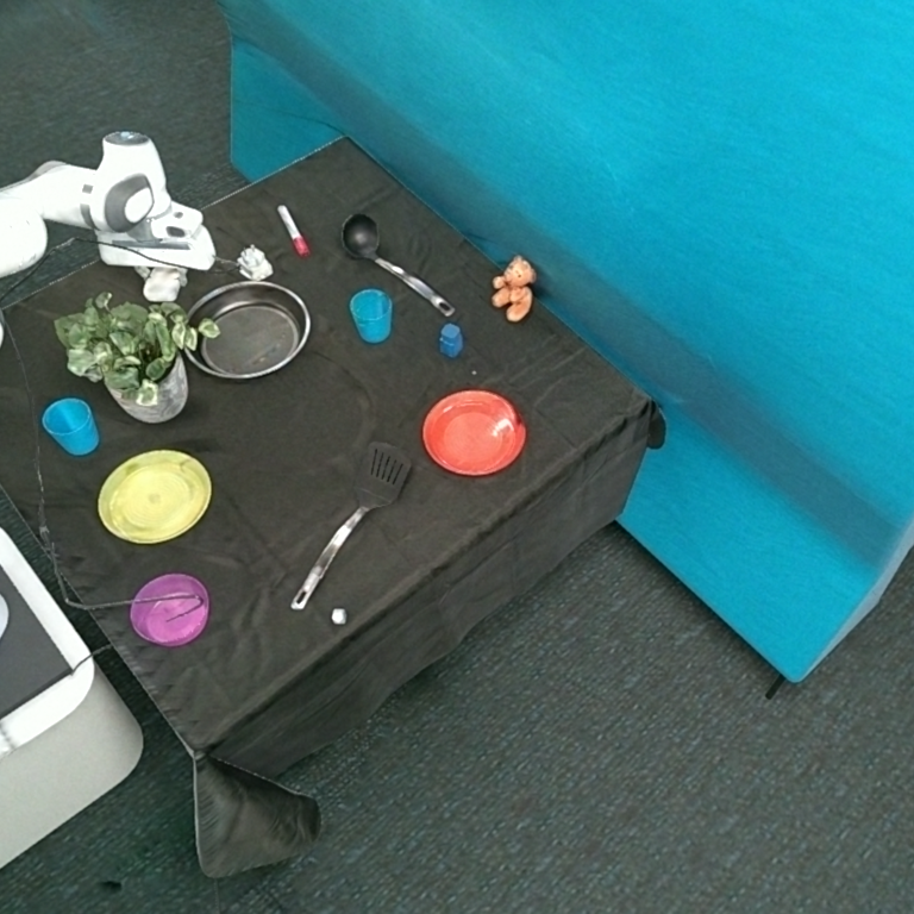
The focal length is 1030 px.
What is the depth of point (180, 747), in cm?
210.2
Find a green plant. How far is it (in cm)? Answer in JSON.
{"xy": [135, 375], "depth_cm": 171.3}
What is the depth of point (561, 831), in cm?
206.0
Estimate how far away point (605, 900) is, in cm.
199.5
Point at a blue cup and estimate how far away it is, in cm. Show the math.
Pixel: (368, 306)
Endpoints: (370, 290), (370, 341)
Size in the image = 341 - 290 = 51 px
Real size ~ 9.7 cm
Depth = focal length * real size / size in the image = 1030 * 9.7 / 51 = 195.9 cm
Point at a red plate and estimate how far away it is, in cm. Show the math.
Pixel: (461, 421)
Endpoints: (423, 433), (524, 433)
Size in the image = 524 - 423 = 101 px
Real size ~ 18.3 cm
Depth = focal length * real size / size in the image = 1030 * 18.3 / 101 = 186.6 cm
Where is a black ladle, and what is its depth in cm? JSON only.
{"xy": [363, 245], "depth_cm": 212.7}
